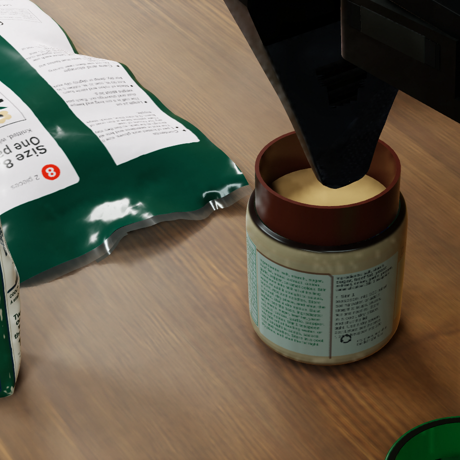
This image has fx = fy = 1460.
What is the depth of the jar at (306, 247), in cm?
59.7
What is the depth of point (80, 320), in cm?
65.3
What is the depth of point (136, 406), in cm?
60.6
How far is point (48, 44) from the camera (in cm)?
81.4
